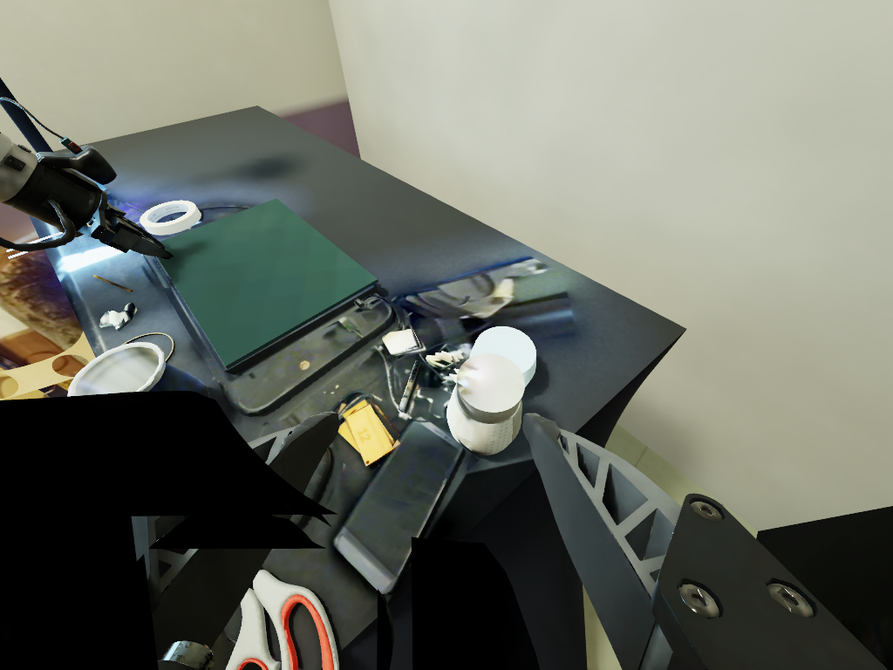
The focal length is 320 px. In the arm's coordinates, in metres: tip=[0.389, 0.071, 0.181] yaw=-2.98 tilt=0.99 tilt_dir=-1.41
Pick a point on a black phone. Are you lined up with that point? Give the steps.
Black phone: pixel (371, 533)
Where the gripper would land if lowered straight down: (439, 522)
Gap right in the picture ≈ -0.067 m
Gap up in the picture ≈ -0.010 m
Picture right, in the arm's axes = (cos(yaw), sin(yaw)) = (cos(-2.98), sin(-2.98)) = (-0.987, -0.161)
Picture up, in the arm's axes = (-sin(yaw), cos(yaw)) = (0.161, -0.987)
Move = gap right * picture right + gap up * picture up = -0.067 * (-0.987, -0.161) + (-0.010) * (0.161, -0.987) = (0.065, 0.021) m
Target = tip + move = (0.389, 0.071) + (0.065, 0.021) = (0.454, 0.092) m
Length of the move = sqrt(0.065^2 + 0.021^2) = 0.068 m
Lined up (within 0.02 m)? 0.068 >= 0.02, so no
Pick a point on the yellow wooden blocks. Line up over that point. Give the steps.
Yellow wooden blocks: pixel (375, 435)
Where the gripper would land if lowered straight down: (439, 522)
Gap right in the picture ≈ -0.076 m
Gap up in the picture ≈ 0.087 m
Picture right, in the arm's axes = (cos(yaw), sin(yaw)) = (cos(-2.98), sin(-2.98)) = (-0.987, -0.161)
Picture up, in the arm's axes = (-sin(yaw), cos(yaw)) = (0.161, -0.987)
Move = gap right * picture right + gap up * picture up = -0.076 * (-0.987, -0.161) + 0.087 * (0.161, -0.987) = (0.089, -0.074) m
Target = tip + move = (0.389, 0.071) + (0.089, -0.074) = (0.478, -0.003) m
Length of the move = sqrt(0.089^2 + (-0.074)^2) = 0.116 m
Lined up before the move (within 0.02 m)? 0.116 >= 0.02, so no
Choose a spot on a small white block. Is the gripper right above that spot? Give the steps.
Small white block: pixel (407, 337)
Where the gripper would land if lowered straight down: (439, 522)
Gap right in the picture ≈ -0.049 m
Gap up in the picture ≈ 0.238 m
Picture right, in the arm's axes = (cos(yaw), sin(yaw)) = (cos(-2.98), sin(-2.98)) = (-0.987, -0.161)
Picture up, in the arm's axes = (-sin(yaw), cos(yaw)) = (0.161, -0.987)
Move = gap right * picture right + gap up * picture up = -0.049 * (-0.987, -0.161) + 0.238 * (0.161, -0.987) = (0.087, -0.227) m
Target = tip + move = (0.389, 0.071) + (0.087, -0.227) = (0.476, -0.156) m
Length of the move = sqrt(0.087^2 + (-0.227)^2) = 0.243 m
Lined up (within 0.02 m)? 0.243 >= 0.02, so no
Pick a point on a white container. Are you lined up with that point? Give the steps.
White container: pixel (486, 413)
Where the gripper would land if lowered straight down: (439, 522)
Gap right in the picture ≈ 0.045 m
Gap up in the picture ≈ 0.072 m
Picture right, in the arm's axes = (cos(yaw), sin(yaw)) = (cos(-2.98), sin(-2.98)) = (-0.987, -0.161)
Picture up, in the arm's axes = (-sin(yaw), cos(yaw)) = (0.161, -0.987)
Move = gap right * picture right + gap up * picture up = 0.045 * (-0.987, -0.161) + 0.072 * (0.161, -0.987) = (-0.033, -0.078) m
Target = tip + move = (0.389, 0.071) + (-0.033, -0.078) = (0.356, -0.007) m
Length of the move = sqrt((-0.033)^2 + (-0.078)^2) = 0.085 m
Lined up (within 0.02 m)? 0.085 >= 0.02, so no
